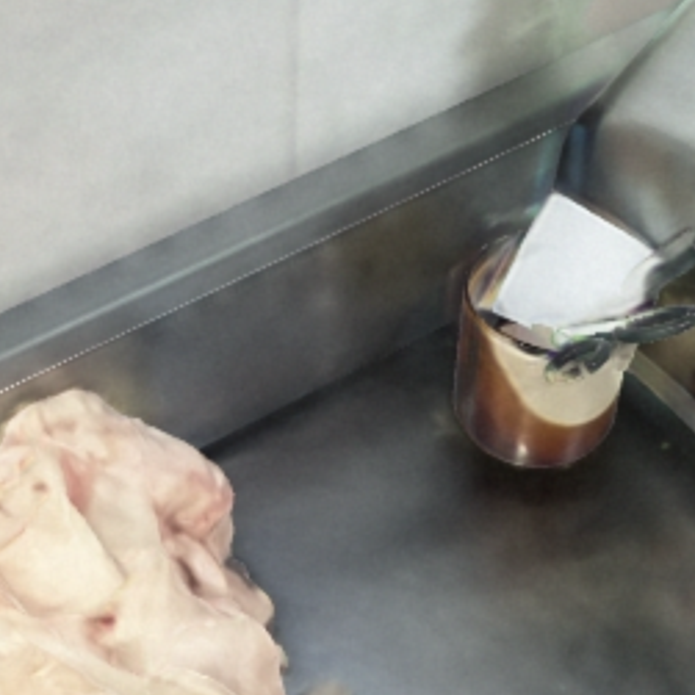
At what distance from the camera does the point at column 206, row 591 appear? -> 39.8 inches
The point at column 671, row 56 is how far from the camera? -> 41.6 inches
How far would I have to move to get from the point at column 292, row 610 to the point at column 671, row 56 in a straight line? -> 11.6 inches
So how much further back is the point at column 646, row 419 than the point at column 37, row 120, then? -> 7.2 inches
